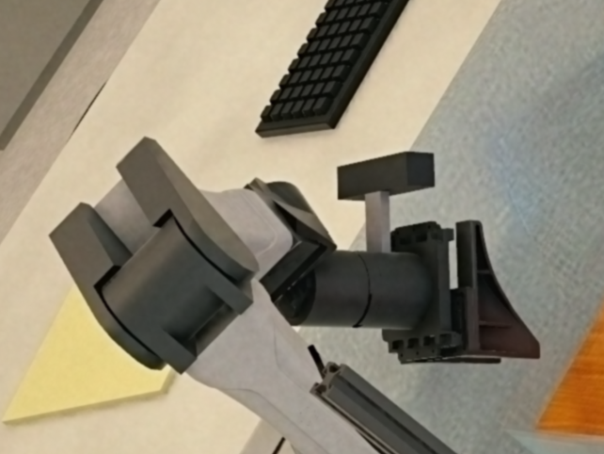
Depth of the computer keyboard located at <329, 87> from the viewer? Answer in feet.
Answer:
It's 9.0 feet away.
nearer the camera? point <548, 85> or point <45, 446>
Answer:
The nearer one is point <548, 85>.
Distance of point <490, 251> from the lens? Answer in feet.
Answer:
That's 7.6 feet.
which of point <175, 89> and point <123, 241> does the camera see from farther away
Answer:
It's point <175, 89>.
